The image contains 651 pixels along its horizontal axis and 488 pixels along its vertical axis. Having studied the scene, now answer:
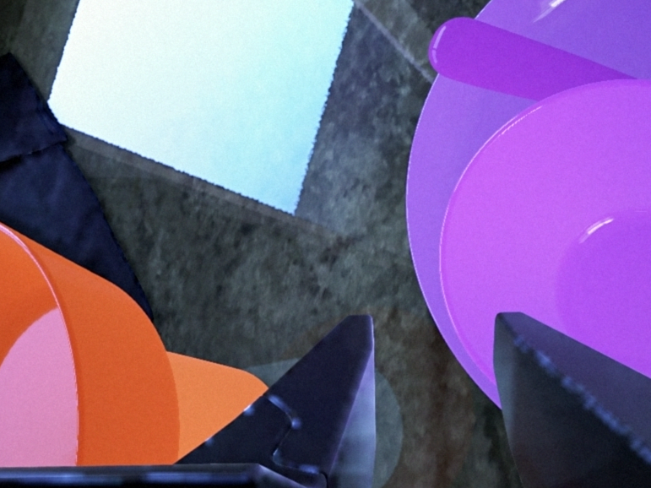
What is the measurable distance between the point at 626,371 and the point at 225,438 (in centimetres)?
4.8

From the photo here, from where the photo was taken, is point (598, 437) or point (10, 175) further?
point (10, 175)

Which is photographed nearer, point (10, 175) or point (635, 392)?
point (635, 392)

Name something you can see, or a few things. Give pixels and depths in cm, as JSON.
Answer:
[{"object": "purple knife", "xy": [477, 63], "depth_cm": 23.0}]

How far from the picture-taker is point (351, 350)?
0.09 meters

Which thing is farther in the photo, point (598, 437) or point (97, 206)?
point (97, 206)

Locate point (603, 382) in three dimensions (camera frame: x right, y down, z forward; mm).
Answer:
(32, 16, 77)

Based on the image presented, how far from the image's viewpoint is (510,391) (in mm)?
99

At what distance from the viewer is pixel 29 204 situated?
1.237 feet

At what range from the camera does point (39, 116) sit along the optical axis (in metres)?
0.38

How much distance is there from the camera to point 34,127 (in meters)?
0.39

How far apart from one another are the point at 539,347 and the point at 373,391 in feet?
0.08

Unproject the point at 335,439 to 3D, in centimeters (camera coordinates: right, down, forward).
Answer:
(0.1, 1.9, 6.7)

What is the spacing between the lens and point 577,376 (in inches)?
3.13

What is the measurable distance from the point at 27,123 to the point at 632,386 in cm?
38.2

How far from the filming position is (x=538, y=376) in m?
0.09

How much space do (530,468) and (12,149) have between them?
0.37 metres

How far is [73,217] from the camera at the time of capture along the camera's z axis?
358 millimetres
